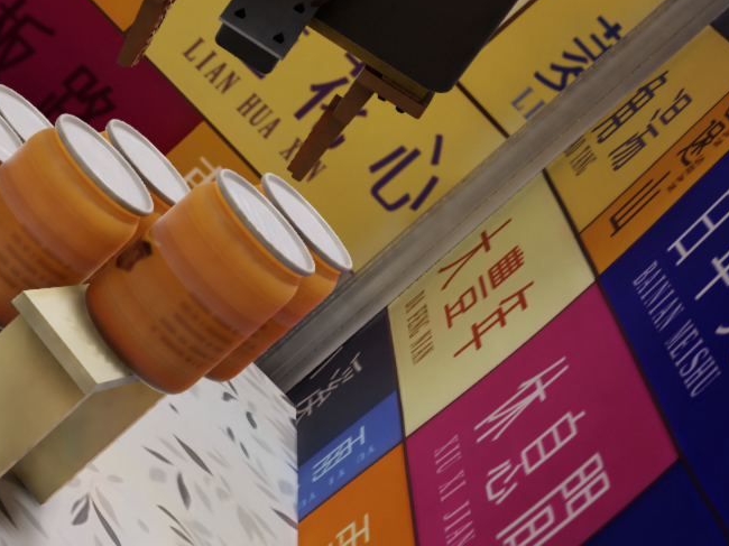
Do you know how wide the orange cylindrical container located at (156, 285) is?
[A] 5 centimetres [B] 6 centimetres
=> B
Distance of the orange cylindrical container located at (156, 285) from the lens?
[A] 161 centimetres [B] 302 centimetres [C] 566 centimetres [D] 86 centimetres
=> D
